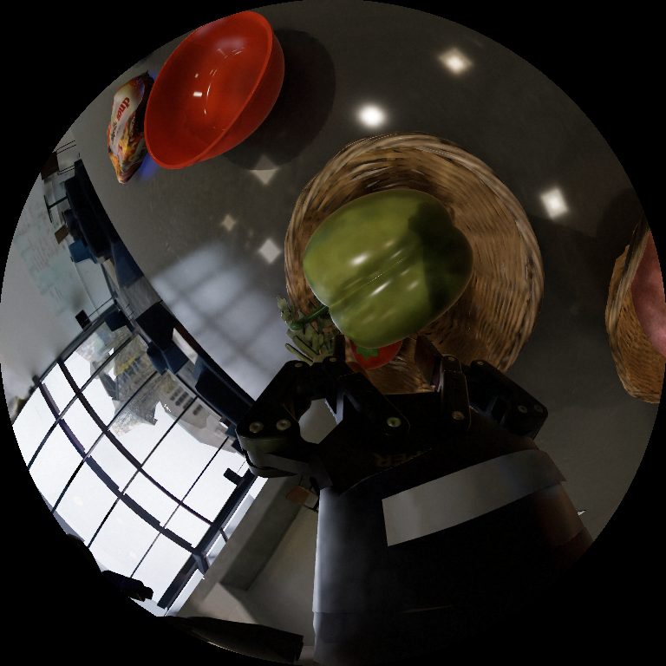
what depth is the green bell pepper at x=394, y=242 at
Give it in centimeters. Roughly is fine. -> 9 cm
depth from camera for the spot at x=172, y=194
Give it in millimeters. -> 216 mm
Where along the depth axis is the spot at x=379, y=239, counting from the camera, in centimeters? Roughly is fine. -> 9 cm
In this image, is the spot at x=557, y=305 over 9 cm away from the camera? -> yes
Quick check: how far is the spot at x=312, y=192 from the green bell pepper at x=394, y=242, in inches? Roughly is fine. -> 2 in
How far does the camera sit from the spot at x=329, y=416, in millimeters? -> 399 mm
